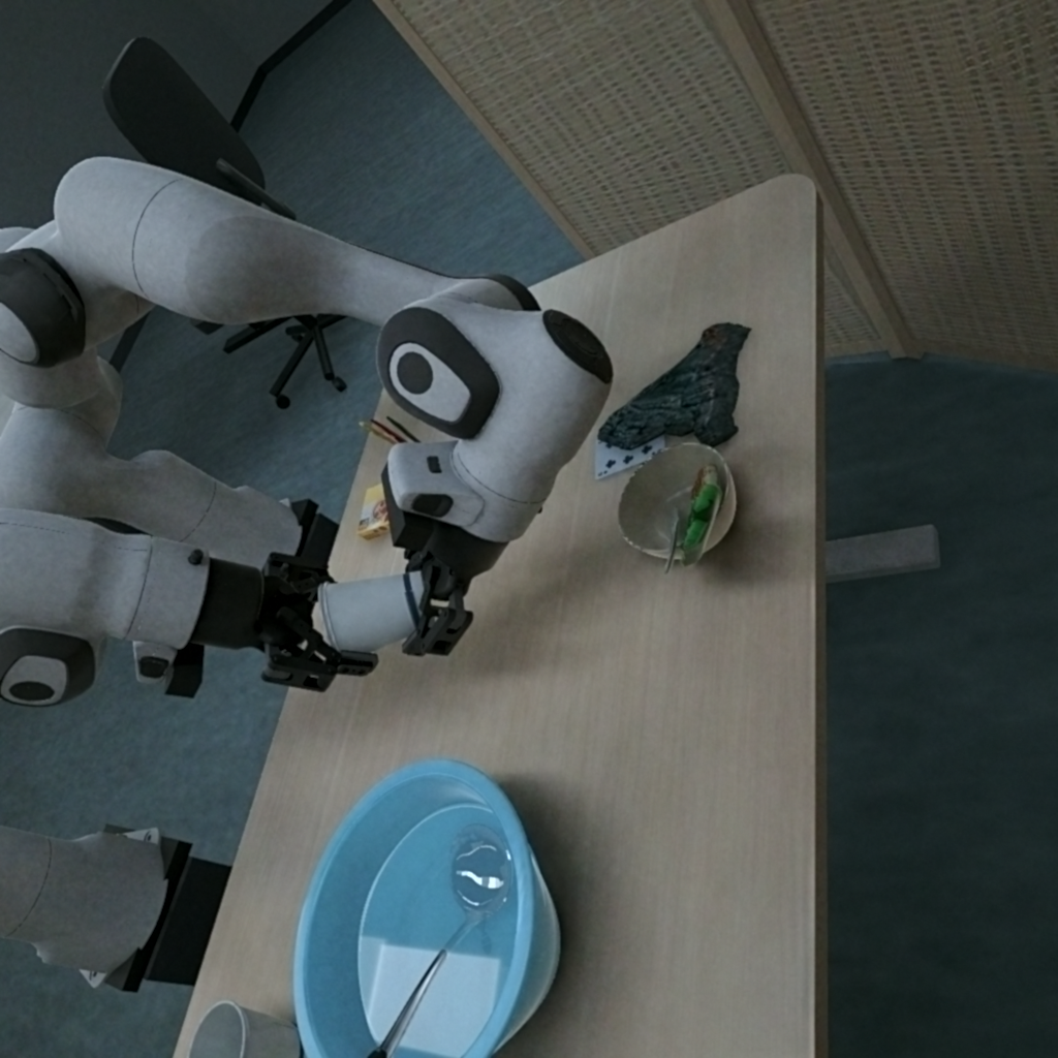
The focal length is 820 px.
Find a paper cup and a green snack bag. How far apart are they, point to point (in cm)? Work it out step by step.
Paper cup: pixel (363, 629), depth ≈ 74.3 cm
Green snack bag: pixel (697, 522), depth ≈ 63.7 cm
Gap in the image plane ≈ 29.6 cm
Depth gap = 74.3 − 63.7 = 10.6 cm
Total distance = √(gap in the image plane² + depth gap²) = √(29.6² + 10.6²) = 31.4 cm
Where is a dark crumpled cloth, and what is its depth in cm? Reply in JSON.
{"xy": [701, 376], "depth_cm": 86.3}
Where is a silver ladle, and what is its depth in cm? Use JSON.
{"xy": [402, 1022], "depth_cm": 63.8}
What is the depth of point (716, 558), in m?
0.761
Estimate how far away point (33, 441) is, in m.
0.968
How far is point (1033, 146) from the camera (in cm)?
100.9
